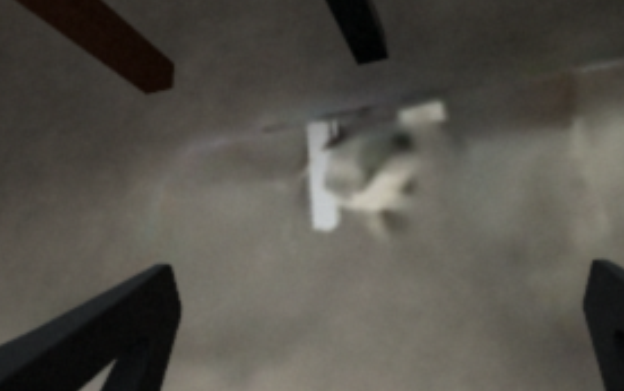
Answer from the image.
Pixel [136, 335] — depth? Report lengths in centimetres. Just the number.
10.2
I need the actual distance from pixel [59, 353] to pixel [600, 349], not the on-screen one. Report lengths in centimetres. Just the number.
9.7
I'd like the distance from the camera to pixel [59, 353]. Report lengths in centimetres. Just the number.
8.2
